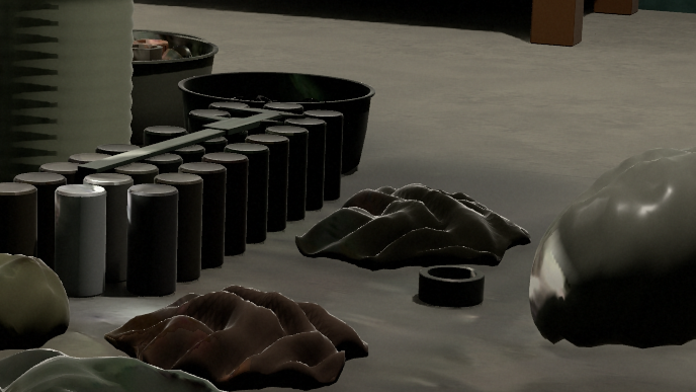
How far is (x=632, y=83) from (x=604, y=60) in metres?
0.227

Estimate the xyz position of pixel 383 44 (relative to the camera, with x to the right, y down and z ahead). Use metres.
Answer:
(0.056, -0.236, 3.226)

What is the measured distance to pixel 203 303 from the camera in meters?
1.485

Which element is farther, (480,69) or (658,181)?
(480,69)

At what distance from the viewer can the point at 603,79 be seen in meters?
2.949

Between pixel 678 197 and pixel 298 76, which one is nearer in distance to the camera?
pixel 678 197

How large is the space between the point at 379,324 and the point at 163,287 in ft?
0.606

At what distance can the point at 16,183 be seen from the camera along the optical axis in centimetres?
167.8

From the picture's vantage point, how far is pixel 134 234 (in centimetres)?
167.1

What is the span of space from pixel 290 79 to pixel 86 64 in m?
0.350

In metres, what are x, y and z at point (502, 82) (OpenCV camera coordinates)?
(0.215, -0.158, 2.884)

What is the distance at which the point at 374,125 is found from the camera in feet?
8.233

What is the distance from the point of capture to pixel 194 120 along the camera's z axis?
203.0cm

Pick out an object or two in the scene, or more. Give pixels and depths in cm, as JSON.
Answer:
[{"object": "upright metal cylinder", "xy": [74, 265], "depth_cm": 165.8}, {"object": "reddish-brown rag", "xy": [211, 340], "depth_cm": 144.0}]

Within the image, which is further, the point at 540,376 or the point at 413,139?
the point at 413,139

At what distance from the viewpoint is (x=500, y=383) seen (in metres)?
1.482

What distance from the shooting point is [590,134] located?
2.505m

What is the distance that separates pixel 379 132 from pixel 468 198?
49.4 cm
